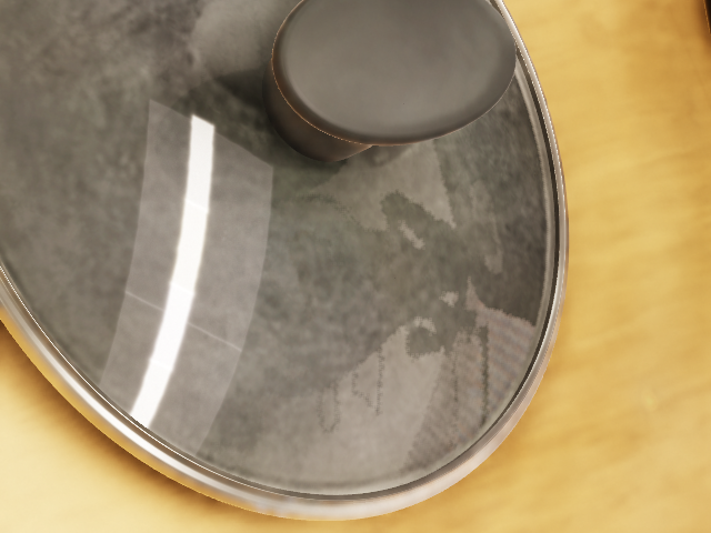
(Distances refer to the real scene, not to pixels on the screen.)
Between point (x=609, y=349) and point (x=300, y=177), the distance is 11.8 cm.
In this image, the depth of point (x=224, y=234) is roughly 54.4 cm.
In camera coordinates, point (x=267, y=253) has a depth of 54.9 cm.
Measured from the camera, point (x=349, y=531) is 57.6 cm away.
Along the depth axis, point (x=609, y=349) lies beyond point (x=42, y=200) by 11.6 cm.
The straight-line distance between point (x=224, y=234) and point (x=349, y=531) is 7.4 cm.
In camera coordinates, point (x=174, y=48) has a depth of 55.0 cm.
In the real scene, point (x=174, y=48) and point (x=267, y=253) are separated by 4.5 cm, point to point.
